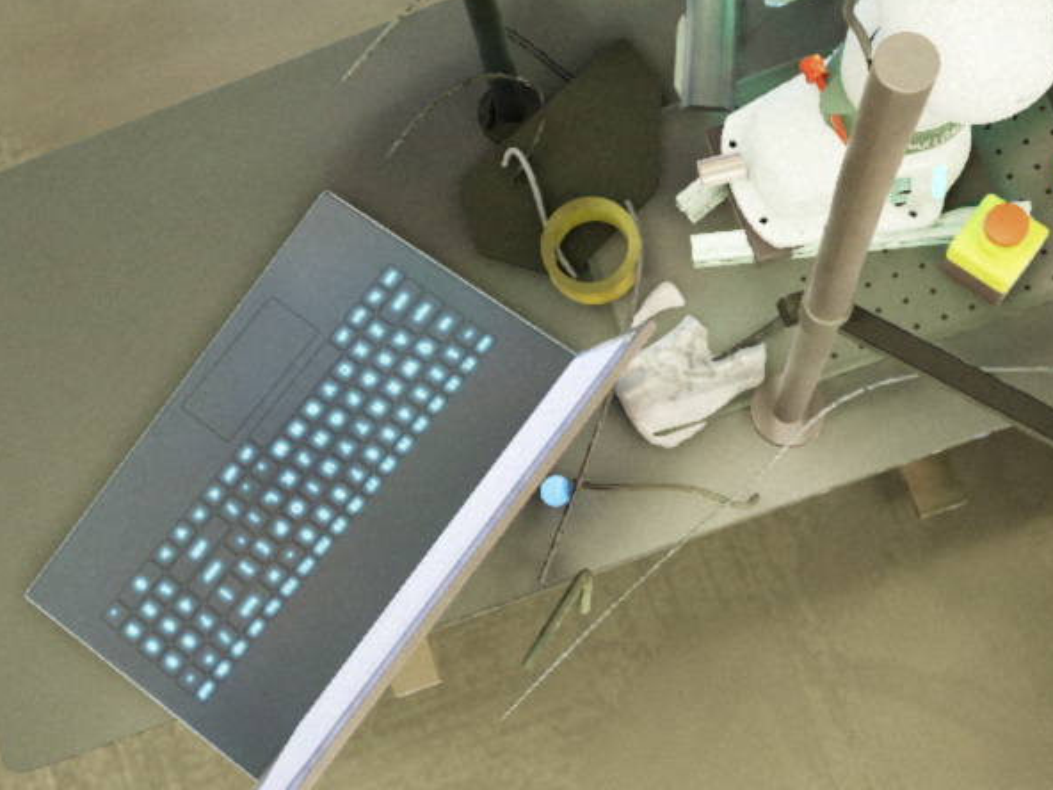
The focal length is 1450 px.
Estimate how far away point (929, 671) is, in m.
2.080
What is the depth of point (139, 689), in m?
1.374
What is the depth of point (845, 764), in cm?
207.0
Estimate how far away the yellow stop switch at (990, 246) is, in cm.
123.4
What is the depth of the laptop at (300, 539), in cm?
133.9
